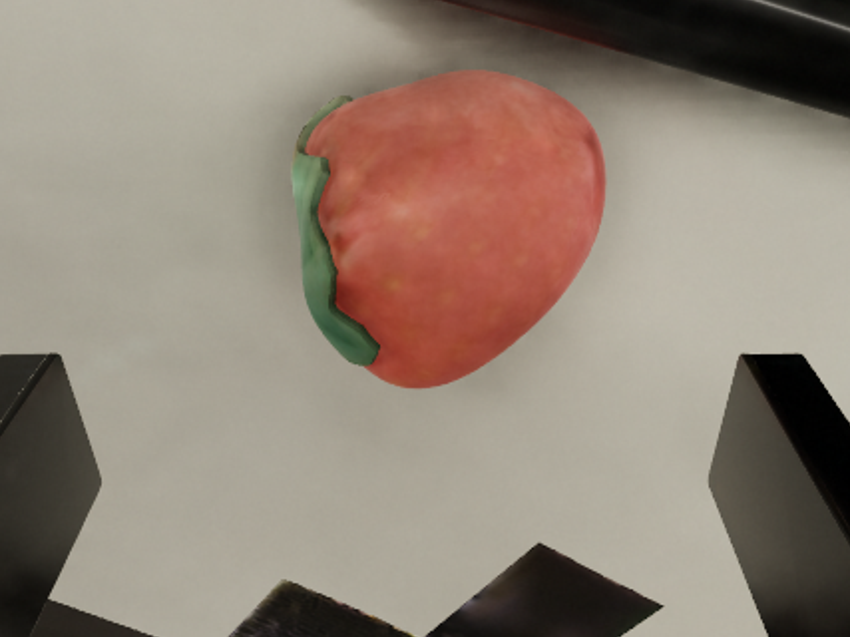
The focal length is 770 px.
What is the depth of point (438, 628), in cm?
24.7
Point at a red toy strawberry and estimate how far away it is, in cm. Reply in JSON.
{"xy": [426, 180], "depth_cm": 11.4}
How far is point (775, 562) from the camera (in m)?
0.080
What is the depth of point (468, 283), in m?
0.117
